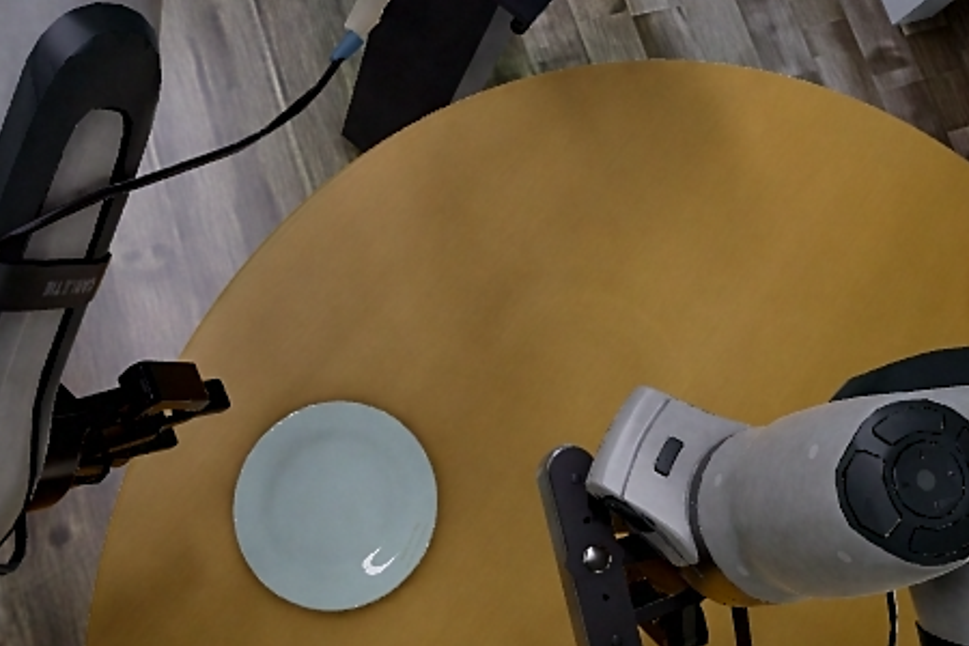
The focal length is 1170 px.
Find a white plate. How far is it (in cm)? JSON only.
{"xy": [375, 496], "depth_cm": 92.5}
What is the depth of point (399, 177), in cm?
101.4
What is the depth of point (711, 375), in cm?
103.1
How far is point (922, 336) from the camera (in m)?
1.097
